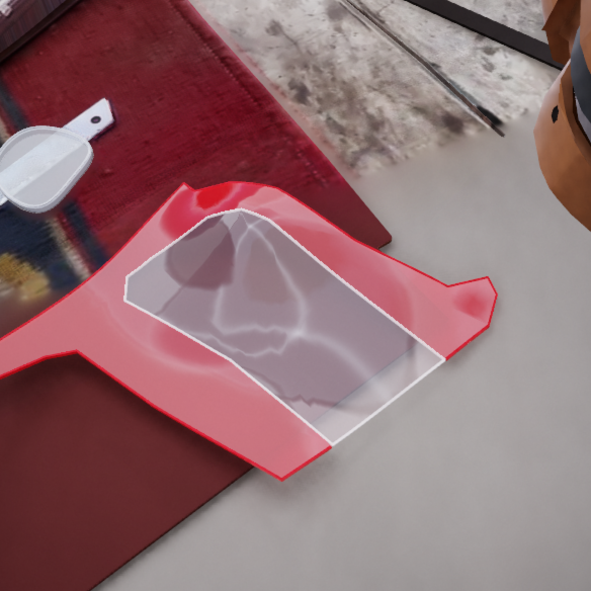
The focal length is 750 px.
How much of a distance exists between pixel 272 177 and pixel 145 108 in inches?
3.65

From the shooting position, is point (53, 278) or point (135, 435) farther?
point (53, 278)

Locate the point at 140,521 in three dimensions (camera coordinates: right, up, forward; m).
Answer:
(-0.063, -0.092, 0.306)

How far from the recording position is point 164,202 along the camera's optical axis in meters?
0.386

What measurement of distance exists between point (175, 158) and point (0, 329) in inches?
5.09

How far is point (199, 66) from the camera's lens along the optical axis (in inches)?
17.60

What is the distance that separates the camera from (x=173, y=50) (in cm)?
45.6

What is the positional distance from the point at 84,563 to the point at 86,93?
0.269 metres

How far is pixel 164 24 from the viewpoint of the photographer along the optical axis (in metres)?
0.469

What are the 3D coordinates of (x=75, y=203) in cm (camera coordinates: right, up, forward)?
(-11.7, 4.9, 39.6)

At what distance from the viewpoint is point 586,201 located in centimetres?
17.9

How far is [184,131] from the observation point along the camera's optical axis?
16.52 inches

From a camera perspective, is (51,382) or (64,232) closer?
(51,382)

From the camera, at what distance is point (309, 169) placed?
15.77 inches

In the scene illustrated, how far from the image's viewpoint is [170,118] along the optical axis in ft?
1.395

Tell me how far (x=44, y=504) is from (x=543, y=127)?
0.804ft

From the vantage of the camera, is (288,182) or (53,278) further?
(288,182)
